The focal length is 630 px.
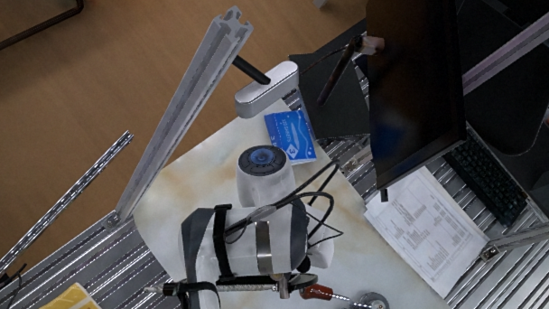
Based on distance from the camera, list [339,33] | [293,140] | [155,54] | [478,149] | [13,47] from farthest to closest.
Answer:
[339,33] > [155,54] > [13,47] > [478,149] > [293,140]

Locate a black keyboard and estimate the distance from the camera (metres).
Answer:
[491, 175], 1.716 metres

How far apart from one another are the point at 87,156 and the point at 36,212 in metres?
0.254

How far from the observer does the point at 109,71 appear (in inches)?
89.70

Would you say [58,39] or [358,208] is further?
[58,39]

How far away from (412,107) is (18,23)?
157.8cm

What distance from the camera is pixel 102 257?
4.403 ft

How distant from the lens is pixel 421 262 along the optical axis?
1582mm

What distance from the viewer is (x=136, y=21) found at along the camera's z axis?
2.379m

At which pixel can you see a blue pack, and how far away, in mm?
(293, 134), 1524 mm

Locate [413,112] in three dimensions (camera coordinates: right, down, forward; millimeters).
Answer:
(270, -82, 1244)

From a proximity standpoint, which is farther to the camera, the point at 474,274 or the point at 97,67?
the point at 97,67

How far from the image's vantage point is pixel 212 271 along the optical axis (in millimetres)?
842

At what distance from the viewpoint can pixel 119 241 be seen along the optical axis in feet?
4.478

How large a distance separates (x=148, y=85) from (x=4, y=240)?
2.424ft

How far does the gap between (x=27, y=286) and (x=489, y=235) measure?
115.0cm

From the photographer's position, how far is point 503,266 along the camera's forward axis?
166.2 centimetres

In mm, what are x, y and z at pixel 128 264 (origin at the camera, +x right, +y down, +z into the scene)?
(-317, 238, 1356)

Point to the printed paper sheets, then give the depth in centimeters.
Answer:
(424, 231), 161.5 centimeters

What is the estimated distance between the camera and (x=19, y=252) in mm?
1335
